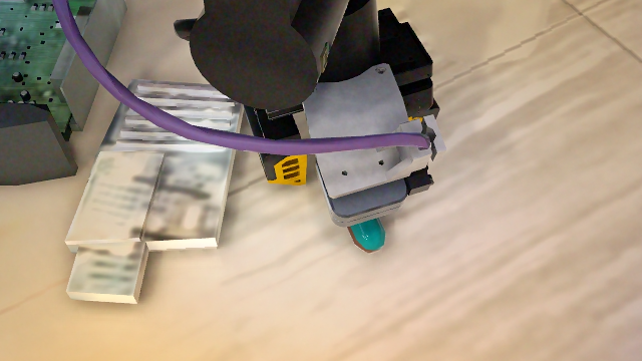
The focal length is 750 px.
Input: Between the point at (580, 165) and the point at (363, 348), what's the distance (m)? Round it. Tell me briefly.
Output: Looks like 0.20 metres.
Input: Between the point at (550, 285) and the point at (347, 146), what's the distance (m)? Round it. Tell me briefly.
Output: Looks like 0.20 metres.
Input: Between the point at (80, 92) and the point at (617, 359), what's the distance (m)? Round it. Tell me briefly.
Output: Looks like 0.39 metres.
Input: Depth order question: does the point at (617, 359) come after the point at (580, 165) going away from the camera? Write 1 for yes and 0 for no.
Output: 0
